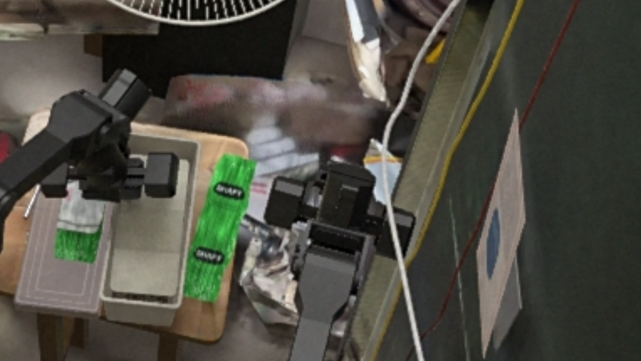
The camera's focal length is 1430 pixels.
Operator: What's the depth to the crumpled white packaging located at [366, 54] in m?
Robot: 2.15 m
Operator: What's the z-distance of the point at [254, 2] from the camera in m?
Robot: 2.75 m
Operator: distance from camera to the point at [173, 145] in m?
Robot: 2.15 m
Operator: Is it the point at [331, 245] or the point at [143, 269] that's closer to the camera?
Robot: the point at [331, 245]
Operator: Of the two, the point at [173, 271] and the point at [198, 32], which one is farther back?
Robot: the point at [198, 32]
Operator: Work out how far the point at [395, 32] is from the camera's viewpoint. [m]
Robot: 2.14 m
